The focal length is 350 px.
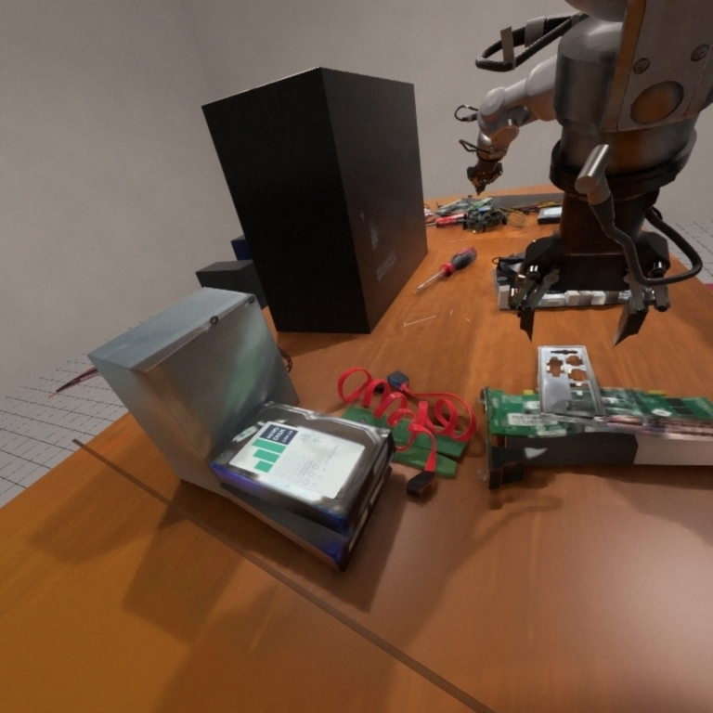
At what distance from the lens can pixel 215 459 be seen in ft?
1.009

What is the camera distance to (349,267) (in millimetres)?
509

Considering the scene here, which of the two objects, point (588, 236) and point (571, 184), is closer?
point (571, 184)

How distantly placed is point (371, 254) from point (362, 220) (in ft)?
0.186

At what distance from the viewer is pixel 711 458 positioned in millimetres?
268

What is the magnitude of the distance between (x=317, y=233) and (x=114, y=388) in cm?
32.3

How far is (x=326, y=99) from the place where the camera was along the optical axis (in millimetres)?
407

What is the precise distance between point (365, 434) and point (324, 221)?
12.54 inches

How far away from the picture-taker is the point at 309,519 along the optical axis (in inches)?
10.47

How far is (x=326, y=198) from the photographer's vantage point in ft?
1.534

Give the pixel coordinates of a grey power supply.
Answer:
(188,386)

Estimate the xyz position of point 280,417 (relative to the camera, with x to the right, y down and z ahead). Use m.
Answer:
(-0.075, 0.060, 0.344)

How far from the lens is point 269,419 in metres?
0.344

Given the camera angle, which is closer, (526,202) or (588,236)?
(588,236)

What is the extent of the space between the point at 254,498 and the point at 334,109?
445 mm

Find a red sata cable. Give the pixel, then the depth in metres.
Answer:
(427, 481), 0.297 metres

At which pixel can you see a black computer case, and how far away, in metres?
[335, 243], 0.497 metres

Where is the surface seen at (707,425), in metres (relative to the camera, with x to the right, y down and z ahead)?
(0.260, 0.051, 0.258)

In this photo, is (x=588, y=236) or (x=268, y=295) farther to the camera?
(x=268, y=295)

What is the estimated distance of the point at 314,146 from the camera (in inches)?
17.25
